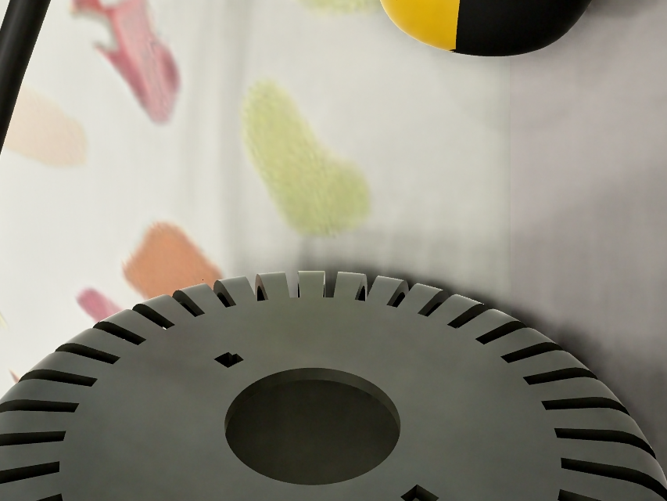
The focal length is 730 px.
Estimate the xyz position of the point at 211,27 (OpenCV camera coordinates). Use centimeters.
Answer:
(-2.0, -3.7, 12.1)

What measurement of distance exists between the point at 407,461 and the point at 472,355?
0.078ft

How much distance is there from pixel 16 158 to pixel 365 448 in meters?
0.100

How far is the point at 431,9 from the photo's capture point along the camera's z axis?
0.075m

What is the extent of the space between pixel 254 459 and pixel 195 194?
5.6cm

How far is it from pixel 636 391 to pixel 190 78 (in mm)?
91

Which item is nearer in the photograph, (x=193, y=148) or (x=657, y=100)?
(x=657, y=100)

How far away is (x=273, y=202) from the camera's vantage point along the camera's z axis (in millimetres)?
134

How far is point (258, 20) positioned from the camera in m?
0.116

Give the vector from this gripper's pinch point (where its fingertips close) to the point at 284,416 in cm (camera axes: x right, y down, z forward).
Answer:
(-0.8, -0.7, 4.3)

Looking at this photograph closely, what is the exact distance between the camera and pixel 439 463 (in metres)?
0.084

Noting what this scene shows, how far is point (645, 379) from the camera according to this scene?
0.114 metres

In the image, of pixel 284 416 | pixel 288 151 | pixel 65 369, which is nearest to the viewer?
pixel 65 369

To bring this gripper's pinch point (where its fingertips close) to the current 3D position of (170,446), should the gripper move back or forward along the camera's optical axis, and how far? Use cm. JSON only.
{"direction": "back", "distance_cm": 1.9}

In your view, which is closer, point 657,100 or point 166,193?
point 657,100

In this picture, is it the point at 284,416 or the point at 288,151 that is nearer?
the point at 288,151

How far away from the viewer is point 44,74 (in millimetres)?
146

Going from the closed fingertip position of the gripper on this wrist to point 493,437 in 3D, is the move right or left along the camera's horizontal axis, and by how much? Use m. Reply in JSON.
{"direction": "right", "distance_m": 0.021}

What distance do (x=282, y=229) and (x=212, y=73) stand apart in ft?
0.100

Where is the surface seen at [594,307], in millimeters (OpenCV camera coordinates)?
(40, 9, 112)

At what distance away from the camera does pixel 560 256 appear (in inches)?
4.33

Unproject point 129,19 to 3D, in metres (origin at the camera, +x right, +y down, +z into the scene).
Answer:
(-0.036, -0.041, 0.129)

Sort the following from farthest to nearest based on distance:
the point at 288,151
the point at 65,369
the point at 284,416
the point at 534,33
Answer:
1. the point at 284,416
2. the point at 288,151
3. the point at 65,369
4. the point at 534,33

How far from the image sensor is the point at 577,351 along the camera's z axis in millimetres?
117

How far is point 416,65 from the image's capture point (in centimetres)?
10.7

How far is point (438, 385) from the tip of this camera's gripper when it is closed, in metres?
0.028

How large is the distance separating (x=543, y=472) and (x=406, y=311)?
3.6cm
